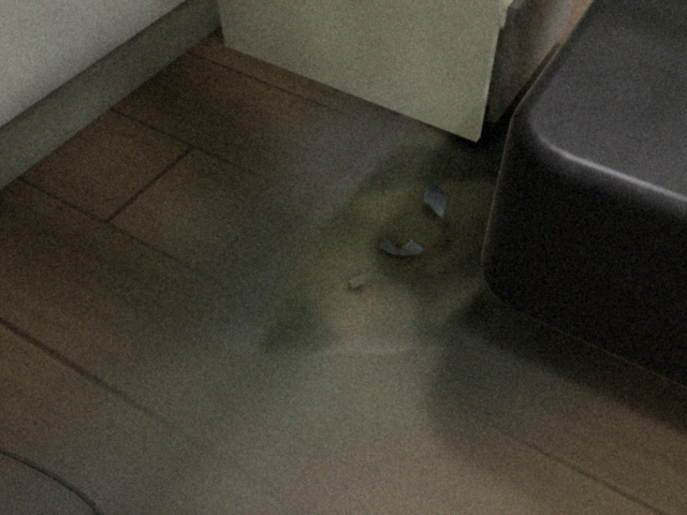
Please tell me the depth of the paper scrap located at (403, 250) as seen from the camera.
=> around 94.7 centimetres
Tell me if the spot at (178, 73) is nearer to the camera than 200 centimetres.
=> yes
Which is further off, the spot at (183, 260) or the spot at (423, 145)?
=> the spot at (423, 145)
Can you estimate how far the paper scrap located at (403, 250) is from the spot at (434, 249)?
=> around 4.4 centimetres
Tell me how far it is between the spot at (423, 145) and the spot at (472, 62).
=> around 15.3 centimetres
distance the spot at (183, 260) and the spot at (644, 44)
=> around 62.1 centimetres
